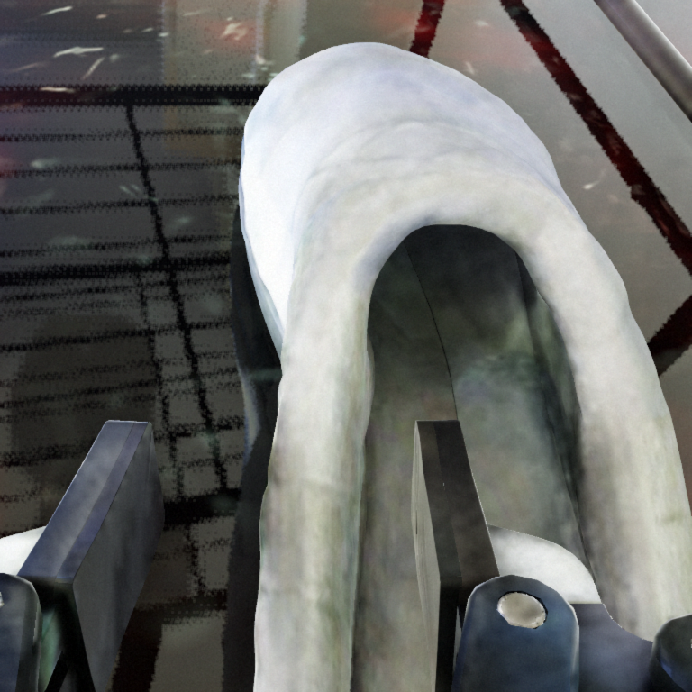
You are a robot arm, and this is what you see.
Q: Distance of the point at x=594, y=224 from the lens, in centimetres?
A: approx. 26.3cm
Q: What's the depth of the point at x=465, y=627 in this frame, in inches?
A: approx. 2.9in
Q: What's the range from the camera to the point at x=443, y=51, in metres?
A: approx. 0.308m
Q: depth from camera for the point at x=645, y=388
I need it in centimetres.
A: approx. 13.6cm
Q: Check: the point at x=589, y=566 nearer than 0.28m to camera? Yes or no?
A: yes
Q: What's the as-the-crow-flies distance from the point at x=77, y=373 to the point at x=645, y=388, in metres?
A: approx. 0.135m
